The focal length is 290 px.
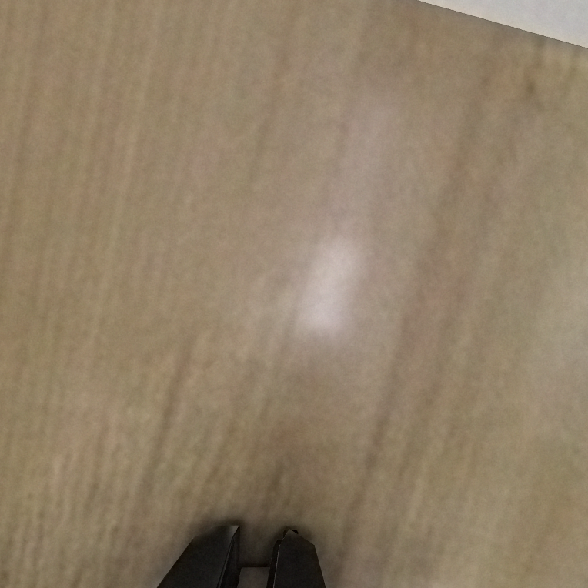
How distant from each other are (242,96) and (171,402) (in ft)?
0.261

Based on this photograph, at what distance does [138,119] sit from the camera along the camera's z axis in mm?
78

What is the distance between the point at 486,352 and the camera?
72 mm

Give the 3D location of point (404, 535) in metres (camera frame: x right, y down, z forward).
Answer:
(0.031, 0.068, 0.073)

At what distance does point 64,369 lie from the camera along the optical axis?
80 mm

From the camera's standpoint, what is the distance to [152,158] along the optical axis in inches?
3.08

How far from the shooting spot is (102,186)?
0.259 ft

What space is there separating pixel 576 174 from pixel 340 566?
12.0 centimetres

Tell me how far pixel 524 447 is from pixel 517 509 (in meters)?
0.018

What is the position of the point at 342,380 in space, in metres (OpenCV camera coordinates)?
(0.014, 0.024, 0.074)

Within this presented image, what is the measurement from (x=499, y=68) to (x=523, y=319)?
0.061 metres

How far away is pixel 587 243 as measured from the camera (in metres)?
0.070

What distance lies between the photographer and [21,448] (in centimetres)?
8.1

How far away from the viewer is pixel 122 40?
0.079 metres

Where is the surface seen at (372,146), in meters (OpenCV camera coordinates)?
(0.020, -0.035, 0.074)

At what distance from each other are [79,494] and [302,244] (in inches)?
3.64

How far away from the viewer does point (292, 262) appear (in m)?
0.076

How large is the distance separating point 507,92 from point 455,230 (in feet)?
0.111
